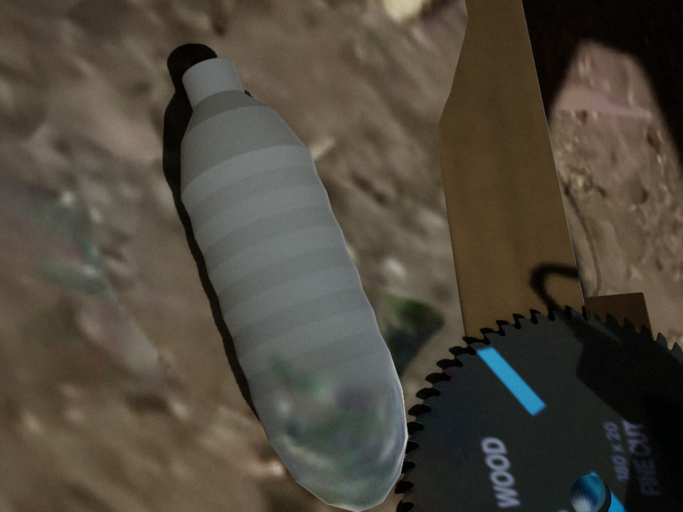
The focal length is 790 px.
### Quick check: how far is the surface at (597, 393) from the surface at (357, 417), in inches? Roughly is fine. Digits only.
5

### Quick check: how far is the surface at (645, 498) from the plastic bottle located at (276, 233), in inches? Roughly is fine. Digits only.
9

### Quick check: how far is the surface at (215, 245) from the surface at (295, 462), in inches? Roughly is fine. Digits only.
4

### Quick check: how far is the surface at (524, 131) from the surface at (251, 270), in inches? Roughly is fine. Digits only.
7

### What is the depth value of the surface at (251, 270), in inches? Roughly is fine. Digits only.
13

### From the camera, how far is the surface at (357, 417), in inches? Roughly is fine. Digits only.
12

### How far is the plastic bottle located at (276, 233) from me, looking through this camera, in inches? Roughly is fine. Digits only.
13

